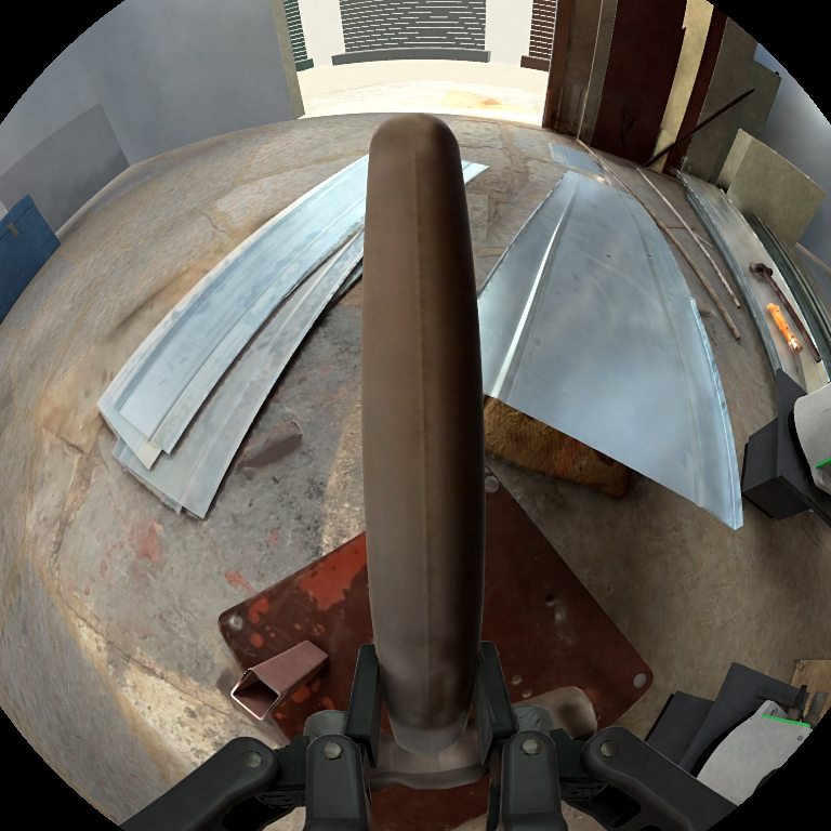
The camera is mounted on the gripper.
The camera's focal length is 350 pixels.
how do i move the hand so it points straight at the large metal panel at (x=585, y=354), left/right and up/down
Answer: Move 11.9 cm to the right and 10.4 cm up.
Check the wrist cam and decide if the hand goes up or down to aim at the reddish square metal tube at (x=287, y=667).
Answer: Move the hand down.
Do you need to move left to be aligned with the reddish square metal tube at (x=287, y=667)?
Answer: yes
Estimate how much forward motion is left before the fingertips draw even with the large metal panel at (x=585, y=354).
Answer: I'd say 15.0 cm.
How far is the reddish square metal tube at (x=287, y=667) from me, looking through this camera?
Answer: About 16.9 cm from the camera.
